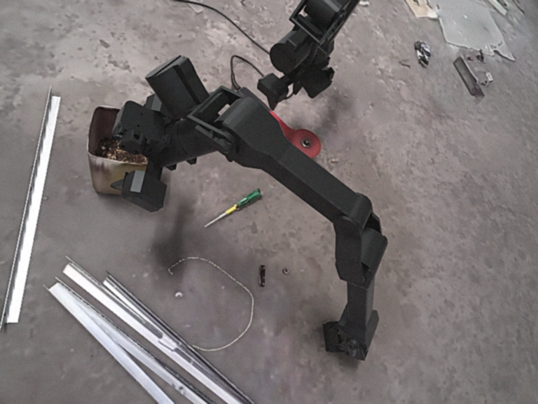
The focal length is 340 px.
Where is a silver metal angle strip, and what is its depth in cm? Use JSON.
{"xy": [19, 269], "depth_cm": 61.4}
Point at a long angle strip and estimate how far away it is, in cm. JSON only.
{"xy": [112, 303], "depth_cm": 64.7}
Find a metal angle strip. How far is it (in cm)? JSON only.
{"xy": [156, 395], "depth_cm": 61.7}
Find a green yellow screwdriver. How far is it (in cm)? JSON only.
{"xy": [246, 200], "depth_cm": 82.4}
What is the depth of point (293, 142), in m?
0.87
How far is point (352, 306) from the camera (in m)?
0.59
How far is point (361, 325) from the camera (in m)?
0.63
